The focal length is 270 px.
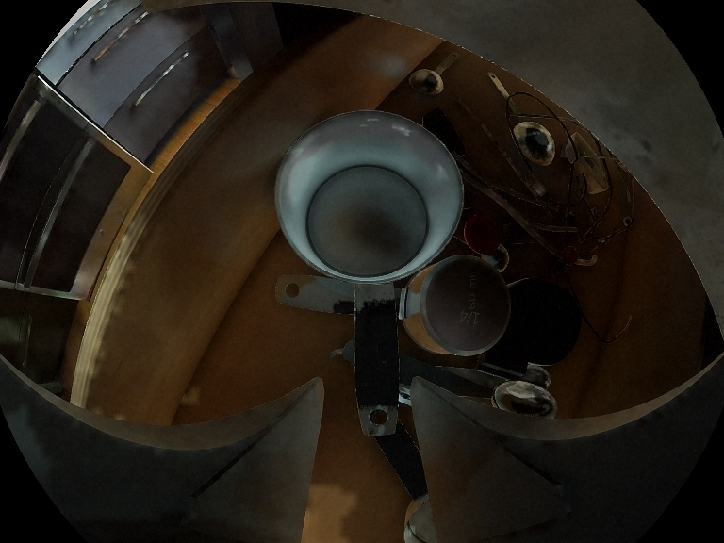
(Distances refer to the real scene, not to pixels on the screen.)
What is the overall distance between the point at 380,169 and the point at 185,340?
0.15 meters

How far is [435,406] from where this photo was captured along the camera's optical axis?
0.07 m

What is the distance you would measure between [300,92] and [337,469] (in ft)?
0.65

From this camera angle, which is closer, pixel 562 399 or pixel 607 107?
pixel 607 107

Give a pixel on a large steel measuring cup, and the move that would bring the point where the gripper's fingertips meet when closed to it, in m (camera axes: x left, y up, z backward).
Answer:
(381, 212), offset (-0.009, 0.084, -0.048)

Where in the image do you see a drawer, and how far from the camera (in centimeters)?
(152,57), 58.7 centimeters

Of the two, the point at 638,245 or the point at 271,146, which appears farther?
the point at 638,245

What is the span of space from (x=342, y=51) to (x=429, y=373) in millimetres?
163

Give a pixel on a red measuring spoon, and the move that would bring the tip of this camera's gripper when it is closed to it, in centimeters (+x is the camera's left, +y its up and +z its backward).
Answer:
(479, 234), offset (-6.9, 7.2, -4.3)

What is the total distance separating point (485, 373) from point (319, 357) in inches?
3.81

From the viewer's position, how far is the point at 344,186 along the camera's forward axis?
15.9cm

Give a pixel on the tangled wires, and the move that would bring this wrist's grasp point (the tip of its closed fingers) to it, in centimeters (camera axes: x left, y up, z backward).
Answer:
[569,255], offset (-12.9, 5.9, -2.4)

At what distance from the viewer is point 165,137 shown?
1.00 meters

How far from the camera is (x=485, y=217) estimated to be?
0.477 ft

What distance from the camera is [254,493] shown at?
3.3cm

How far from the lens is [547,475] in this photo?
22 mm

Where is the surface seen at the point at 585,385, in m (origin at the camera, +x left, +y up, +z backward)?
(-0.168, -0.085, -0.136)

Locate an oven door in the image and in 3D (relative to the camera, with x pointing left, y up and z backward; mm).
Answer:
(71, 210), at (1168, 244, -582)

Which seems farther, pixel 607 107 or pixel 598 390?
pixel 598 390

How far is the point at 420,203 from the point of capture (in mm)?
157

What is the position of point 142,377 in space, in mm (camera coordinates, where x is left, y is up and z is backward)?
(103, -50, -88)

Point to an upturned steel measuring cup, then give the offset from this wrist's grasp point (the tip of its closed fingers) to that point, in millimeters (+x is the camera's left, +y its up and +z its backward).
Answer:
[472,313], offset (-47, 30, -3)

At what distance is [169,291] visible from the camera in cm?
8.7
